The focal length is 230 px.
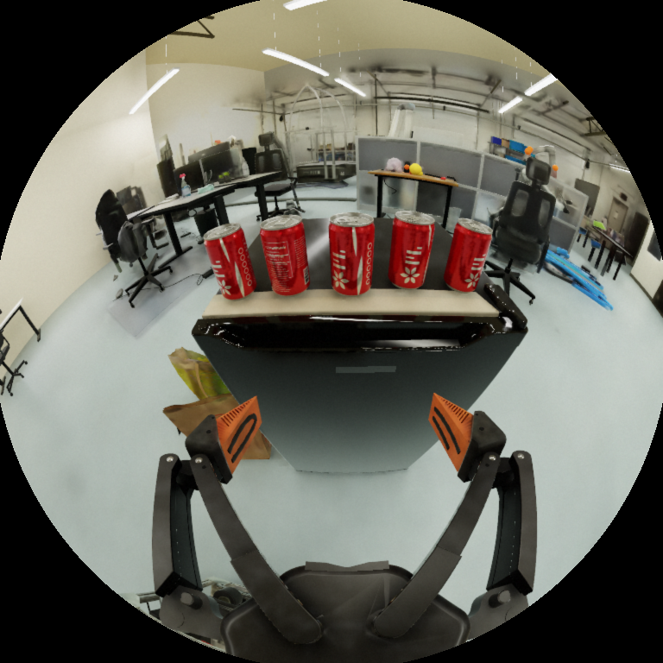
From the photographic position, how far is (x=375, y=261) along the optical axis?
0.381 m

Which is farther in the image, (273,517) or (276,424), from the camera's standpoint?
(273,517)

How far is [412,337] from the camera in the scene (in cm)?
28.8

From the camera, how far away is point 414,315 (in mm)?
278

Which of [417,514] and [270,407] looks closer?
[270,407]

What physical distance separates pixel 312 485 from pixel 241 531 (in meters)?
0.913

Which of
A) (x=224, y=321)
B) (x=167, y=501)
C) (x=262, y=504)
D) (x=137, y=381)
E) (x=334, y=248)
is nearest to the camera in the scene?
(x=167, y=501)

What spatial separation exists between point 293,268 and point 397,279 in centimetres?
14.1

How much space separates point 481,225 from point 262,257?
0.378m

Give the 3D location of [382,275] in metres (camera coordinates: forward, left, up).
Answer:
(0.346, -0.078, 0.086)

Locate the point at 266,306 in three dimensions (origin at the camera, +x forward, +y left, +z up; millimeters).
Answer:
(303, 87, 33)

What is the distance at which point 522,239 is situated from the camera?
50.37 inches

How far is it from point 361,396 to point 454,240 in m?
0.270

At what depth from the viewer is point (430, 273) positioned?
0.351 meters

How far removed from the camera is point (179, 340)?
142.1 centimetres

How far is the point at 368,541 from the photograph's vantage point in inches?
24.31

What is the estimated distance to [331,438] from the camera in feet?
1.649
